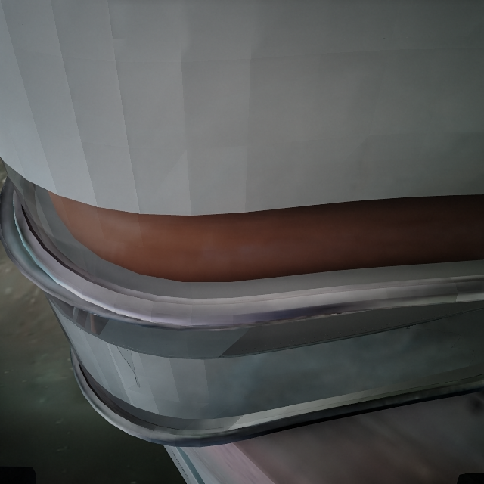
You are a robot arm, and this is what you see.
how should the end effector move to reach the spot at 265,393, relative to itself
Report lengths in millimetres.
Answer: right: 5 millimeters, up: 14 millimeters, forward: 20 millimeters
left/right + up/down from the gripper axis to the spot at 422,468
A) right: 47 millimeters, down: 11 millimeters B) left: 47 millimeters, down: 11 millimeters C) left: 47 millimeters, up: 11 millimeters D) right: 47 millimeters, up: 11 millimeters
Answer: A
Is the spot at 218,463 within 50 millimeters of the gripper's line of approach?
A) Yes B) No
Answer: A
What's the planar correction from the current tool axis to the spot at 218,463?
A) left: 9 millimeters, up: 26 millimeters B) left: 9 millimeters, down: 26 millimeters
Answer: B
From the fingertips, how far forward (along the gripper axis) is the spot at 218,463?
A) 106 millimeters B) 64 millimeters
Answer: B
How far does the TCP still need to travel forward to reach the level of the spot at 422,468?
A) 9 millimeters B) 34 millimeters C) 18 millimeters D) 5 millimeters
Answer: B
